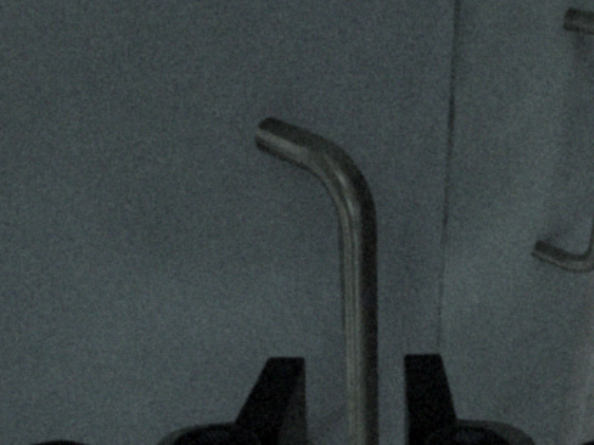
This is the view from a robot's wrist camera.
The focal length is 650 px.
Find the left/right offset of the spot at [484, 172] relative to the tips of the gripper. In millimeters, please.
Right: 42 millimeters.

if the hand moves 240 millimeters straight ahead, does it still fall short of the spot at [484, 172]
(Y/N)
N.

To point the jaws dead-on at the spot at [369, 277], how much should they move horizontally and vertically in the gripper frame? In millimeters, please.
Right: 3 millimeters and up: 25 millimeters.

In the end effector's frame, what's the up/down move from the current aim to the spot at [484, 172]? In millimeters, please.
Up: 44 millimeters.

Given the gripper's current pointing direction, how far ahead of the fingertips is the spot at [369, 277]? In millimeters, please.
7 millimeters.

